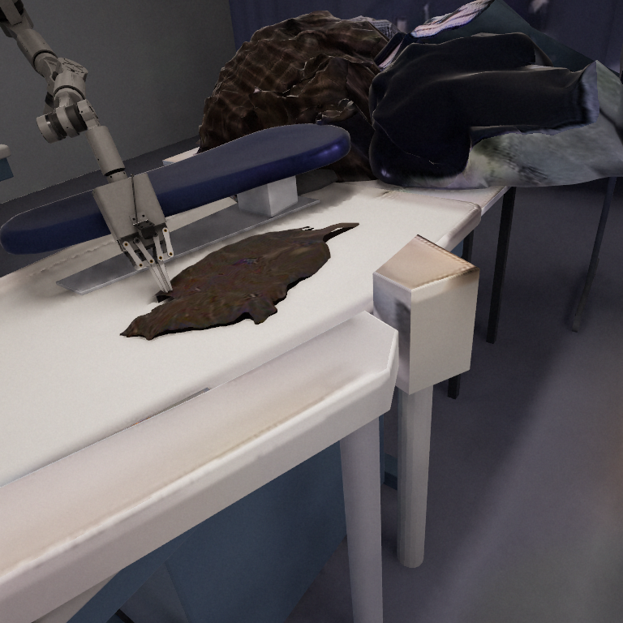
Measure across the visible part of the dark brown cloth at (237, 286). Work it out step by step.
Real size ≈ 42.5 cm
Edge pixels: (124, 330), (329, 251)
Apparent size = √((329 - 124)² + (330 - 251)²) = 220 px
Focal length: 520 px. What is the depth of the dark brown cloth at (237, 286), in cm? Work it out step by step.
Distance from the camera = focal length · real size / apparent size = 520 · 42.5 / 220 = 100.5 cm
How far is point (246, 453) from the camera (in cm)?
54.9
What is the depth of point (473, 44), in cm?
148.1
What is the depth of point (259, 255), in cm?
104.8
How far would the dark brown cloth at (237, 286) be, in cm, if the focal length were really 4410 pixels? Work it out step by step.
Distance from the camera = focal length · real size / apparent size = 4410 · 42.5 / 220 = 851.9 cm
